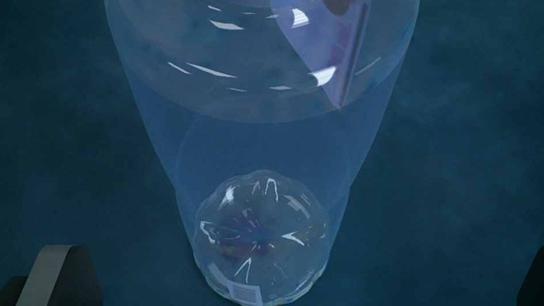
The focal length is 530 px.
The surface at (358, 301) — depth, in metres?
0.214 m
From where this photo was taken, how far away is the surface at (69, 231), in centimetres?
22.5 cm
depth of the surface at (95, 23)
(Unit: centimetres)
27.9 cm
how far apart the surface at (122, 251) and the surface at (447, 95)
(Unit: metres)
0.168 m
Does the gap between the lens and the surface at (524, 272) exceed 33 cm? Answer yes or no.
no
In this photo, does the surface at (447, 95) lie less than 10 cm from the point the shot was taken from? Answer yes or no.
no
